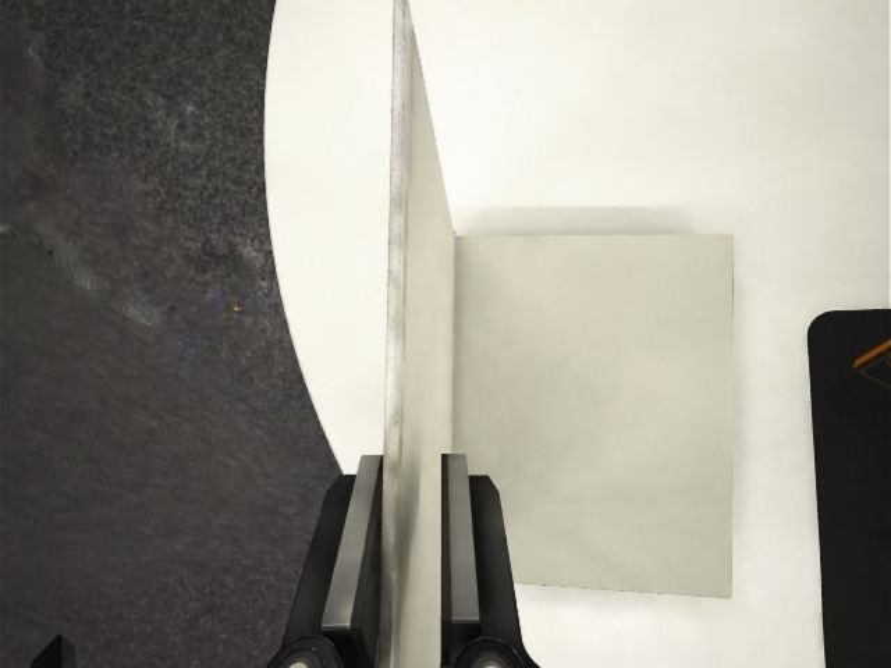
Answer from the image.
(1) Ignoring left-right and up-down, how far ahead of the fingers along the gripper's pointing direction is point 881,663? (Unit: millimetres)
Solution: 33 millimetres more.
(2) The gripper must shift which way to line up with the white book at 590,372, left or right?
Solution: Right.
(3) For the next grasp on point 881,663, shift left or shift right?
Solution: I'm going with right.
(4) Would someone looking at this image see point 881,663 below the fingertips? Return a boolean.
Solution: True.
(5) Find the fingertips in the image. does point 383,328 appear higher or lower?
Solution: Point 383,328 is higher in the image.
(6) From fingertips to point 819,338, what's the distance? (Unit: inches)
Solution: That's about 12.6 inches.
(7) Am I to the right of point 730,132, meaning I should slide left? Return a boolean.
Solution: False
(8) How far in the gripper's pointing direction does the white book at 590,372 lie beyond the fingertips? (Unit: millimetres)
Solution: I'd say 133 millimetres.
